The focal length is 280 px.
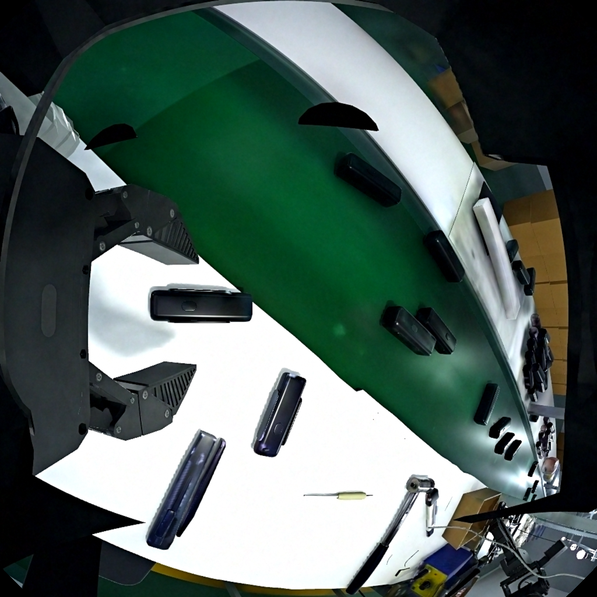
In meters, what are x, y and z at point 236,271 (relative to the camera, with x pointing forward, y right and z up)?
(0.274, -0.062, 0.027)

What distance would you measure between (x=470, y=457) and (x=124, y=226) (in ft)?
2.49

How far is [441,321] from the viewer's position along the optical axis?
0.38 meters

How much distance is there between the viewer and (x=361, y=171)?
317mm

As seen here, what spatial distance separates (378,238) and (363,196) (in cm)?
6.2

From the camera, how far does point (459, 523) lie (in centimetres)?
43.3

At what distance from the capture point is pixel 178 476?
0.21 meters

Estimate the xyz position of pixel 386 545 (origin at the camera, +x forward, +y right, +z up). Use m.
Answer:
(0.327, 0.154, -0.432)

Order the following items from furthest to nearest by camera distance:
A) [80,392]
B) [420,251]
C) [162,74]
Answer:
[420,251], [162,74], [80,392]

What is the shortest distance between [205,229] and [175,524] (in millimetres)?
315

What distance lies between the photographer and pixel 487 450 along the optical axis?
551 mm

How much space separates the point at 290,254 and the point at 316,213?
65 millimetres

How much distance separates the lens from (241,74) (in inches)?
11.06

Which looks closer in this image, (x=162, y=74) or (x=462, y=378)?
(x=162, y=74)

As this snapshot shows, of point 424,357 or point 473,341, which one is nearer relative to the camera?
point 424,357

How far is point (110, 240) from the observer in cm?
9.0

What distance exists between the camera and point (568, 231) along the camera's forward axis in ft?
0.04
